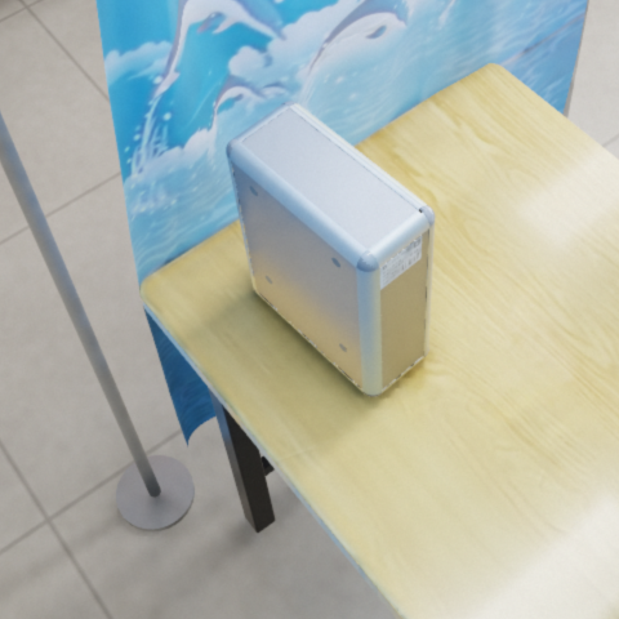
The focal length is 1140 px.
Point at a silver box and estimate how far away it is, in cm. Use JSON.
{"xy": [374, 245], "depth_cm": 106.8}
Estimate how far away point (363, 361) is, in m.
1.22
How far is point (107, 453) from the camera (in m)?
2.10
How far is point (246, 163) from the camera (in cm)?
114.2
